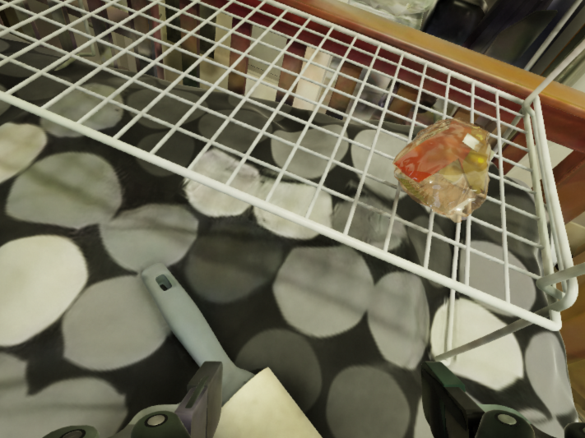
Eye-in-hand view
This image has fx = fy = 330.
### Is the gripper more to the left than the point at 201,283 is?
no

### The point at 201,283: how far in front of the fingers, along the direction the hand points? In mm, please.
190 mm

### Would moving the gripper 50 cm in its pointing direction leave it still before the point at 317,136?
no

